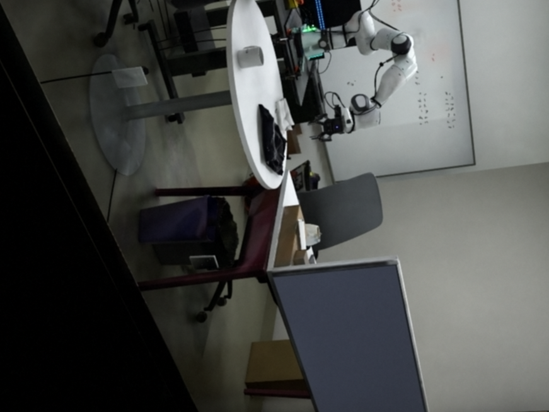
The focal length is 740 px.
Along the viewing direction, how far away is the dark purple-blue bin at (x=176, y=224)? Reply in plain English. Its depth is about 3.66 metres.
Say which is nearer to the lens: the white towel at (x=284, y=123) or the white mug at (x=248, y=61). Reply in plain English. The nearer one is the white mug.
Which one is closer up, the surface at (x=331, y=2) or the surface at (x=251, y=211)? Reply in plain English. The surface at (x=251, y=211) is nearer the lens.
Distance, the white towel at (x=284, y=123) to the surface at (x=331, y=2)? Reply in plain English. About 1.00 metres.
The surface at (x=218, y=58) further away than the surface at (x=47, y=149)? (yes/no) Yes.
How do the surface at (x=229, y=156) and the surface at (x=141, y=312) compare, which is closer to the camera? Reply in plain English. Closer: the surface at (x=141, y=312)
